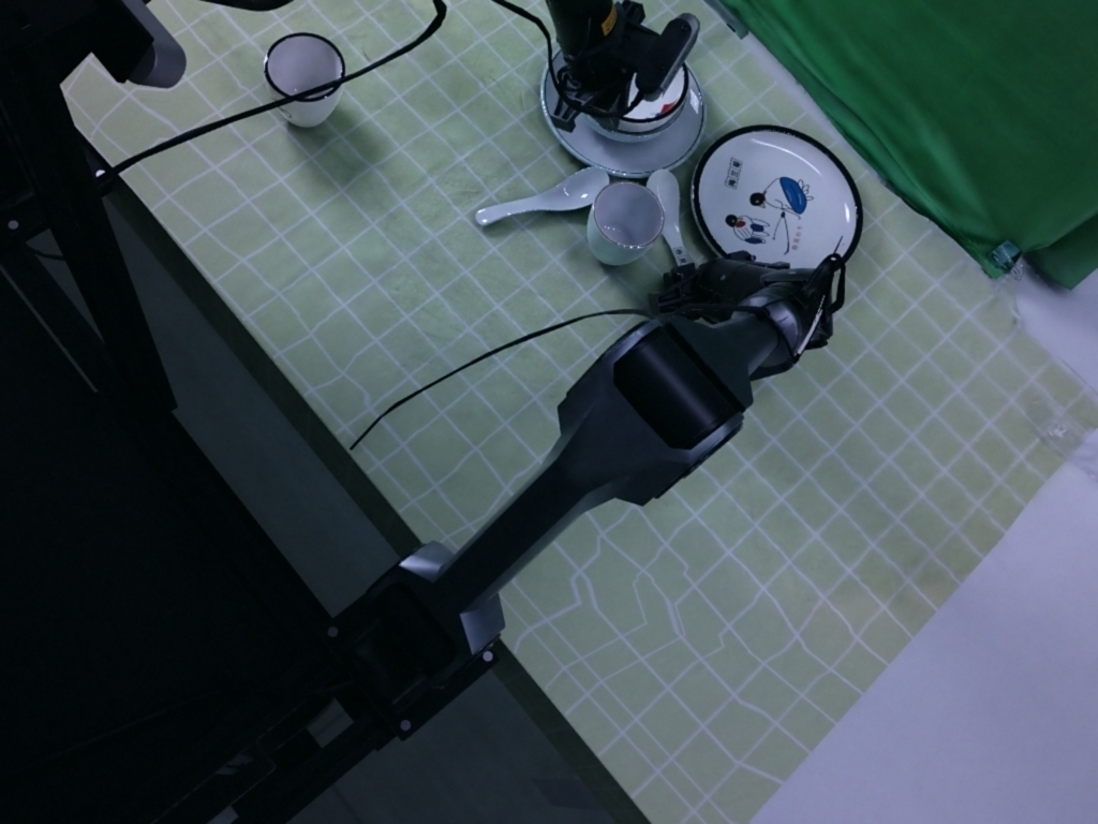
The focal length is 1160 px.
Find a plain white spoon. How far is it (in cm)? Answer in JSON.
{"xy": [581, 189], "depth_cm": 119.7}
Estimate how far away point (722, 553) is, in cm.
111.7
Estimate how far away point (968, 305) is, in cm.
125.2
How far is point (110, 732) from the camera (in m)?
1.003
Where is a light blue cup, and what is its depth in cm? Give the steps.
Location: (629, 212)
Opposite edges: (626, 180), (626, 263)
Span in the image = 263 - 180 = 83 px
Physical span: about 8.1 cm
Distance = focal length * physical span / span in the image = 1160 * 8.1 / 83 = 113.2 cm
